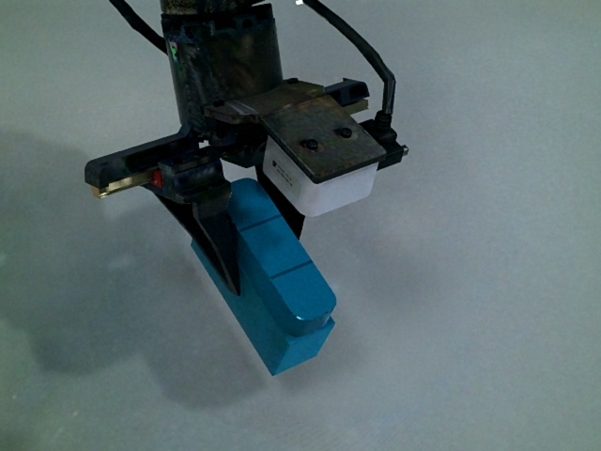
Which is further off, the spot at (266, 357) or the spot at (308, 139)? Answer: spot at (266, 357)
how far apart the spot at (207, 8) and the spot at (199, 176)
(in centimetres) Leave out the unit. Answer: 8.2
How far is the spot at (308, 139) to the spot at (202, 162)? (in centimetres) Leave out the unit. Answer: 6.3
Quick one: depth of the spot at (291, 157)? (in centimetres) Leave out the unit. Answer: 49.7
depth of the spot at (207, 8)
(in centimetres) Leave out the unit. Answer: 52.1
